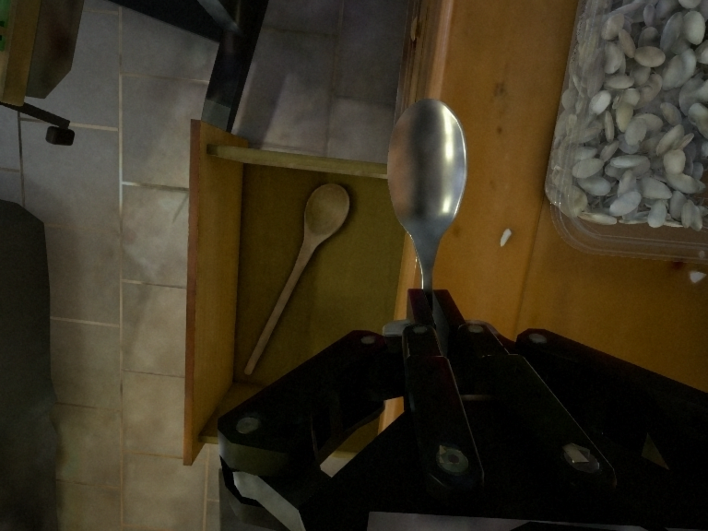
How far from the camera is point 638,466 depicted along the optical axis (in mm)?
78

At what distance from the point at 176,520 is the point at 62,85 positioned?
59.33 inches

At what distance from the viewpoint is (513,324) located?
275mm

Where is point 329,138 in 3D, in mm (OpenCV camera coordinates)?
(-72, -371, 1092)

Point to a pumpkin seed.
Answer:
[621, 118]

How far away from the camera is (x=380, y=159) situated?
109.7 centimetres

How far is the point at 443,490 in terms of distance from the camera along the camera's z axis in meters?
0.067

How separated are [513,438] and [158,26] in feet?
4.407

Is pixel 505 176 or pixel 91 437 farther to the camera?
pixel 91 437

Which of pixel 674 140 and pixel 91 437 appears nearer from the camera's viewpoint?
pixel 674 140

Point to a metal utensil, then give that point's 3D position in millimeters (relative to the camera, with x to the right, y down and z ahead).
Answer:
(429, 163), at (33, -45, 163)

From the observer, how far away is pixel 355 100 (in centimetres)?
106.8

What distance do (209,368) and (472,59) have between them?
0.424 metres

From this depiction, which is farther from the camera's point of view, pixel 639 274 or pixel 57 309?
pixel 57 309

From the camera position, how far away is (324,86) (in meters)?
1.065

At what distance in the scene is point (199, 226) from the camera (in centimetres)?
38.2

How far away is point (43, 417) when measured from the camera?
128.5 centimetres

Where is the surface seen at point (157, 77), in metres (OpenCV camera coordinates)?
(-0.571, -0.544, 1.081)

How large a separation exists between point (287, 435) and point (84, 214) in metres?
1.377

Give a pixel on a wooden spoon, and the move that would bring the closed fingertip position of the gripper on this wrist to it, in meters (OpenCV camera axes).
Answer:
[329,205], offset (-0.066, -0.102, 0.333)

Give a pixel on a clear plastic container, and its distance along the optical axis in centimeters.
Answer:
(591, 44), 17.6 centimeters
